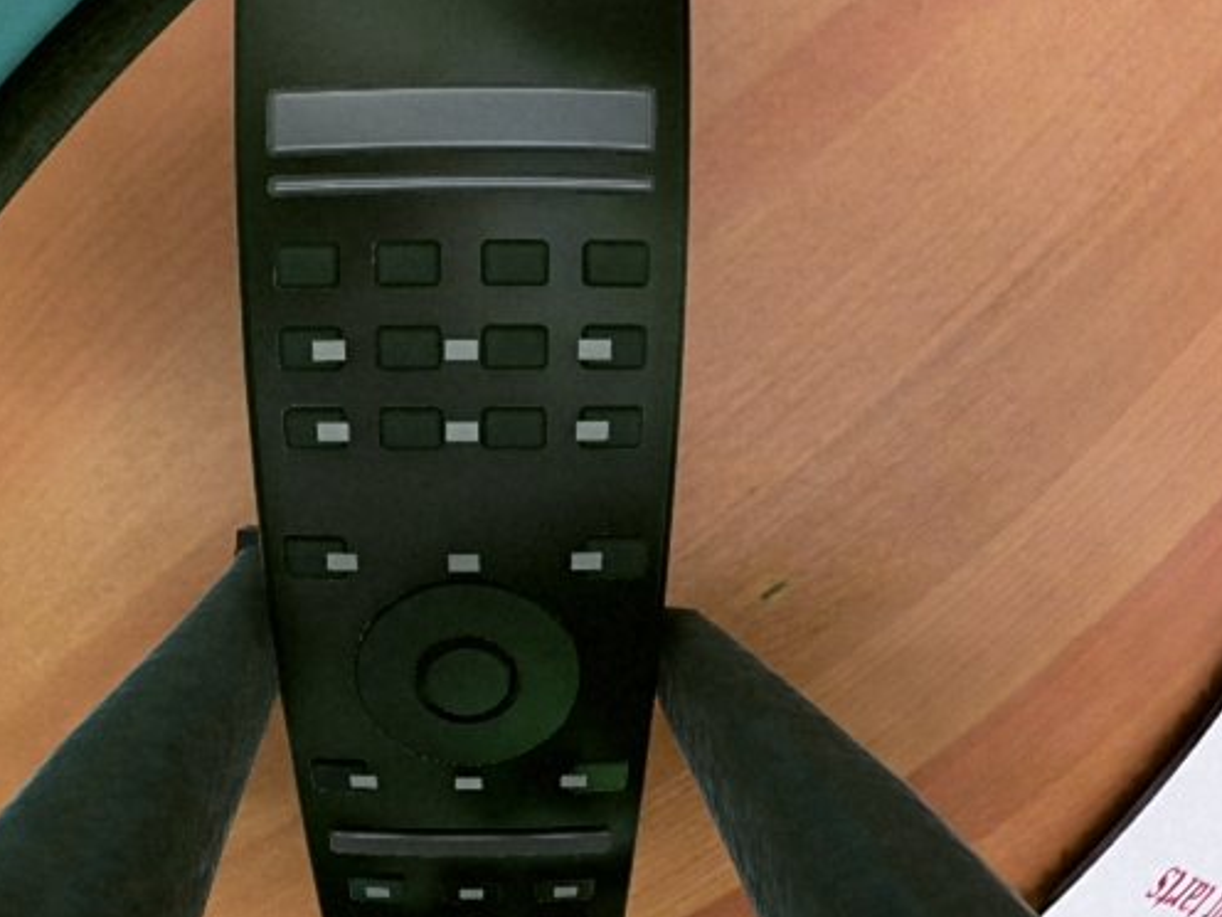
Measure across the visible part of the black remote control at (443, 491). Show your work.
True span ~ 4.2 cm
Opposite edges: (254, 491), (674, 491)
Span in pixels = 674 - 254 = 420 px
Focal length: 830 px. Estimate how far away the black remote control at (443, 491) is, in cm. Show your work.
Depth = focal length * true span / span in pixels = 830 * 4.2 / 420 = 8.3 cm
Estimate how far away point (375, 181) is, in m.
0.071
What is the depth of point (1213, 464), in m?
0.144
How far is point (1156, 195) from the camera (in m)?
0.129
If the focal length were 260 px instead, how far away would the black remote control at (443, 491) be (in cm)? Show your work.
Depth = focal length * true span / span in pixels = 260 * 4.2 / 420 = 2.6 cm
